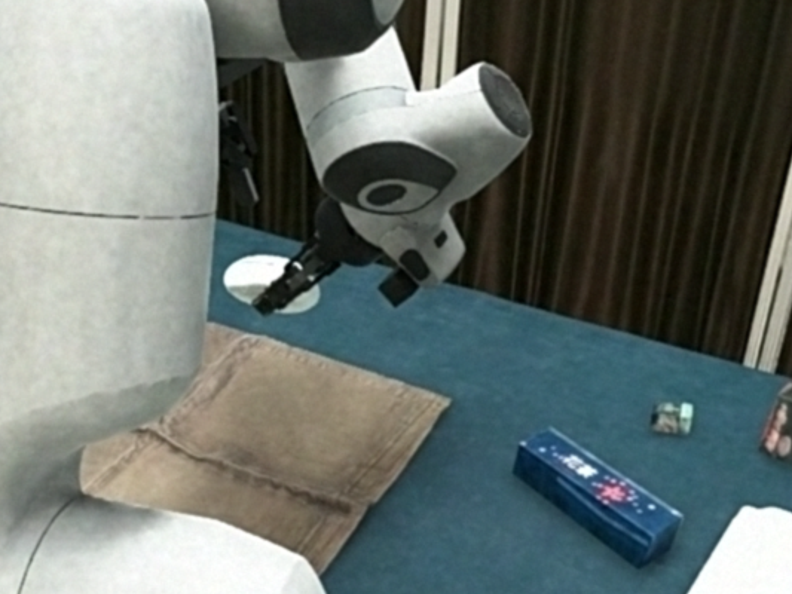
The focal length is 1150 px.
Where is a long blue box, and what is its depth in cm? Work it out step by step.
Position in the image: (638, 532)
Opposite edges: (518, 446), (669, 548)
Size in pixels = sqrt((669 - 518)^2 + (548 - 446)^2) = 182 px
Actual size ≈ 16.8 cm
Distance from the camera = focal length * actual size / size in pixels = 1150 * 16.8 / 182 = 106.2 cm
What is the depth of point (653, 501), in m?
1.058
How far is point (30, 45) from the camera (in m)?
0.447
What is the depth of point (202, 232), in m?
0.487
